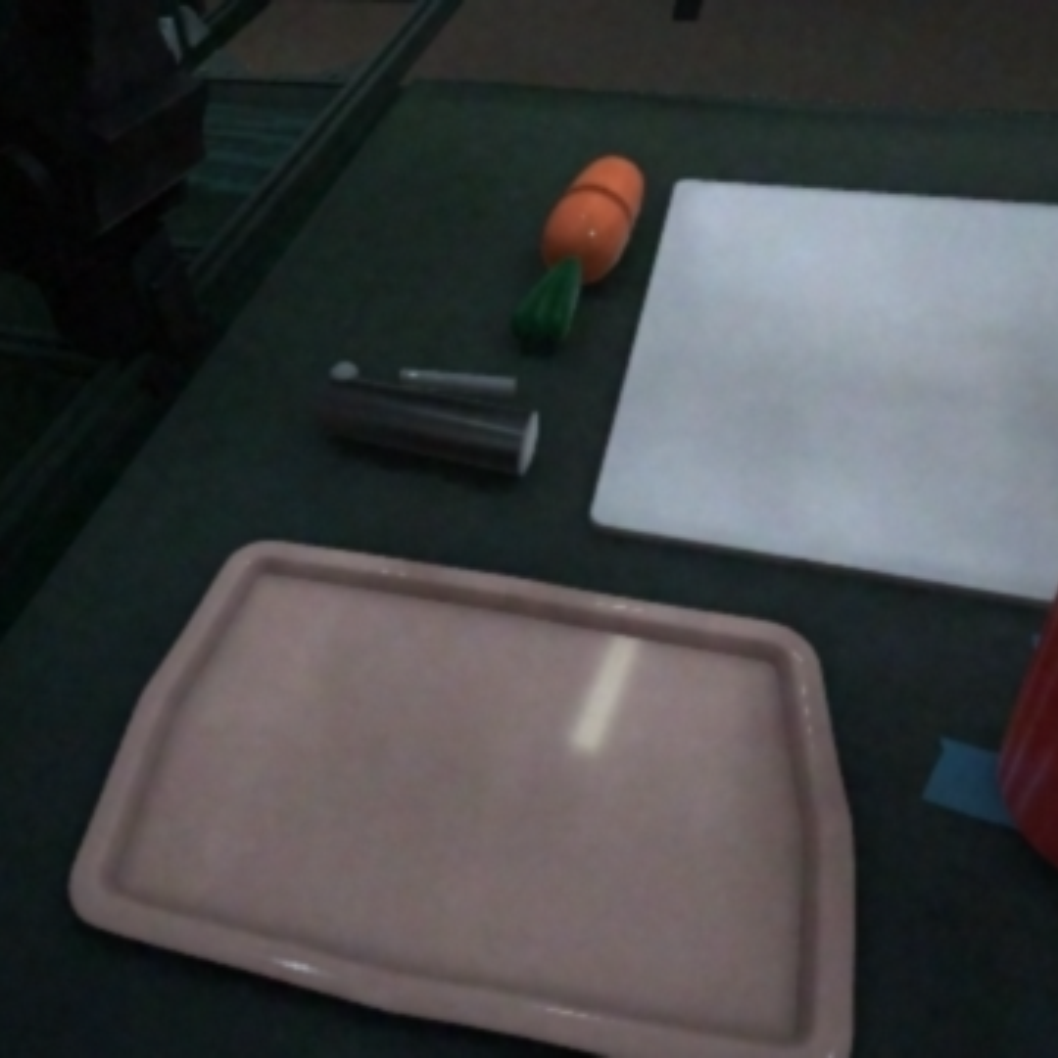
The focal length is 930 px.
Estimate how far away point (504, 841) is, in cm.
28.7
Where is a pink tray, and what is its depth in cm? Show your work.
Position in the image: (674, 836)
Edges: (121, 740), (855, 867)
Span in the image = sqrt((855 - 121)^2 + (867 - 740)^2) = 745 px
Actual span: about 23.0 cm
Depth = focal length * actual span / span in the image = 930 * 23.0 / 745 = 28.7 cm
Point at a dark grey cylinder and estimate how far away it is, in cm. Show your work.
Position in the image: (362, 401)
Edges: (329, 387), (537, 432)
Span in the image = sqrt((537 - 329)^2 + (432 - 387)^2) = 213 px
Actual span: about 9.3 cm
Depth = focal length * actual span / span in the image = 930 * 9.3 / 213 = 40.6 cm
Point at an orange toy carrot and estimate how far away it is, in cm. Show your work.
Position in the image: (595, 204)
Edges: (543, 235), (610, 268)
Span in the image = sqrt((610 - 543)^2 + (268 - 235)^2) = 75 px
Actual span: about 3.8 cm
Depth = focal length * actual span / span in the image = 930 * 3.8 / 75 = 47.1 cm
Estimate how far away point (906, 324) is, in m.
0.435
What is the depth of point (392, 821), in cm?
29.5
